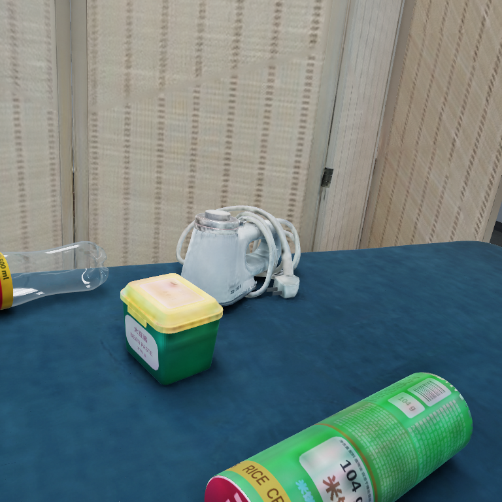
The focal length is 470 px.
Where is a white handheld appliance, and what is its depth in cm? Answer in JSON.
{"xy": [210, 252], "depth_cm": 53.7}
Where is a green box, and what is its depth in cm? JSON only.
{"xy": [147, 347], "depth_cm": 42.2}
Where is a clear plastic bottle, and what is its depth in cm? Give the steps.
Position in the image: (18, 288)
Edge pixels: (48, 249), (55, 293)
Size in the image = √((55 - 48)² + (293 - 249)²) = 45 px
Real size ≈ 5.2 cm
Depth = focal length × real size / size in the image = 470 × 5.2 / 45 = 54.3 cm
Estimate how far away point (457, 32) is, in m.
1.244
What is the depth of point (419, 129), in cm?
131.1
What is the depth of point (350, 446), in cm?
28.5
